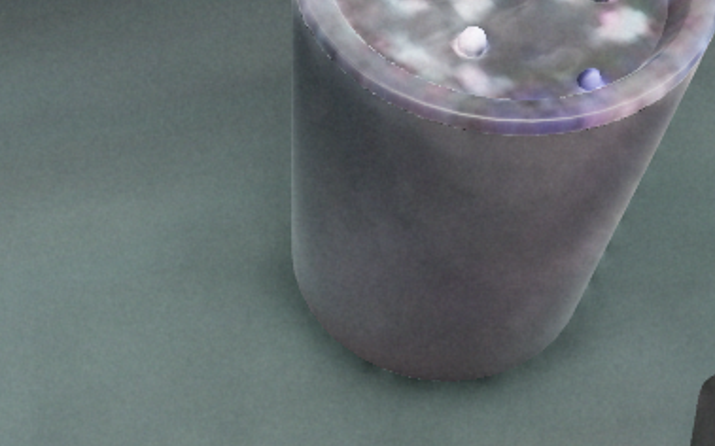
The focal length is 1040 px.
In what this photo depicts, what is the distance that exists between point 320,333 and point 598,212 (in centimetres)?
8.2

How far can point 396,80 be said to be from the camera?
0.542 feet

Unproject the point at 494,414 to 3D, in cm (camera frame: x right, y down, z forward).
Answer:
(3.2, 4.4, 24.2)

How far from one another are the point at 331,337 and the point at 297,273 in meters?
0.02

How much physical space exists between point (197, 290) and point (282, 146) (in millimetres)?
49

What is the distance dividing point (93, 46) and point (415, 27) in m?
0.15

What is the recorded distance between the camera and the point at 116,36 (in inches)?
11.79

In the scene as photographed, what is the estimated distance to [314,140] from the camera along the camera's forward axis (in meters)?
0.19

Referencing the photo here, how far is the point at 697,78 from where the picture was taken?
0.30 m

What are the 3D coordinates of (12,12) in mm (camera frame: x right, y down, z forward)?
(-101, -62, 303)

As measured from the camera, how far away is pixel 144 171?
0.899 ft

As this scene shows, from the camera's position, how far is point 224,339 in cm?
24.8

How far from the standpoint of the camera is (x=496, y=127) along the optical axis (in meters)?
0.16

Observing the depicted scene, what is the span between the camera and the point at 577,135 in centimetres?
16.6
